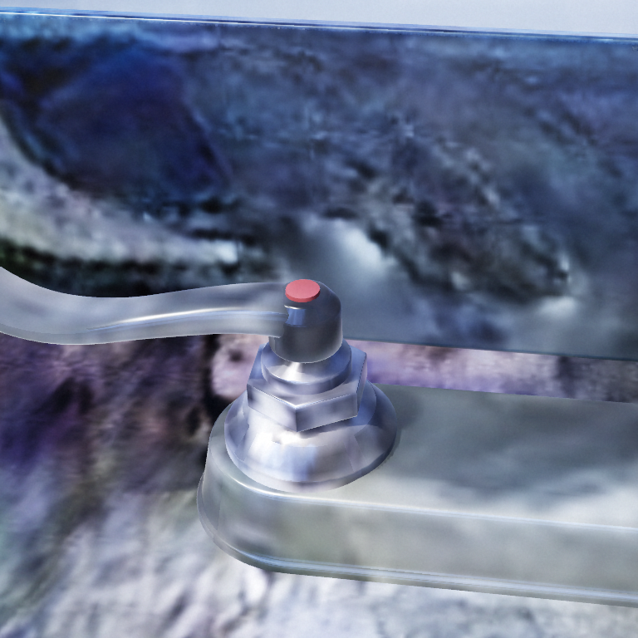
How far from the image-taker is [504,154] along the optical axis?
427 mm

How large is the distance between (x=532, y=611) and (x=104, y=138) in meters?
0.17

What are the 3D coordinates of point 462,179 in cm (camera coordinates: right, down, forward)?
(3.8, -3.7, 43.4)

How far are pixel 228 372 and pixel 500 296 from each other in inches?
3.12

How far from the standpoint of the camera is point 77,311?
38.4 cm

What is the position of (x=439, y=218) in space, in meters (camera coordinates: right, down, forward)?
(0.032, -0.027, 0.443)

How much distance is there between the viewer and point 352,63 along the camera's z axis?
0.42m

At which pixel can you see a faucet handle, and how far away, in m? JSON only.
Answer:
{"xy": [313, 311], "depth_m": 0.377}

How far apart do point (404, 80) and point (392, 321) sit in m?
0.08

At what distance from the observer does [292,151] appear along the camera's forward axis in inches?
17.26

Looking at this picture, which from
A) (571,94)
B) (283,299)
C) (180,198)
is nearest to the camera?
(283,299)

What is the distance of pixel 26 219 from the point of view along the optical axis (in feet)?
1.53

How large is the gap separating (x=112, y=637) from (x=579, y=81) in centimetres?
17.7

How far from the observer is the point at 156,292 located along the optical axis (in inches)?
18.70

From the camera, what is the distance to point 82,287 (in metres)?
0.48

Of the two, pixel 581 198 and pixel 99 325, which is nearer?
pixel 99 325

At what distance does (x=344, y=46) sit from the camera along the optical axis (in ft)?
1.37

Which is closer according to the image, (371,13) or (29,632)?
(29,632)
